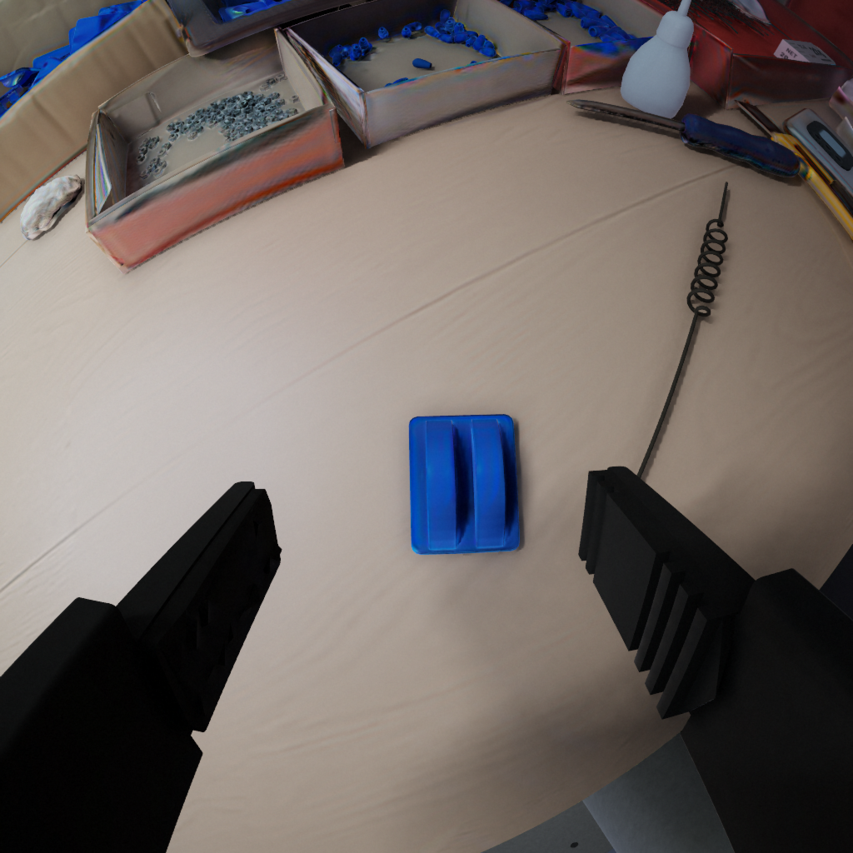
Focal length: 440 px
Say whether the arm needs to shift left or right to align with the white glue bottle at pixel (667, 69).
right
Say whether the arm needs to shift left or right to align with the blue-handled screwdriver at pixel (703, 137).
right
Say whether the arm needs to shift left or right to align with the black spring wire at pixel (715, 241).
right
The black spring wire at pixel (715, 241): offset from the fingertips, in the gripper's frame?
right: 0.127 m, then up: 0.067 m, then forward: 0.108 m
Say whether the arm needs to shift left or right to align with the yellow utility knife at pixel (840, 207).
right
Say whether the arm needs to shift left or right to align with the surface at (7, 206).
left
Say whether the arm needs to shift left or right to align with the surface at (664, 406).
right
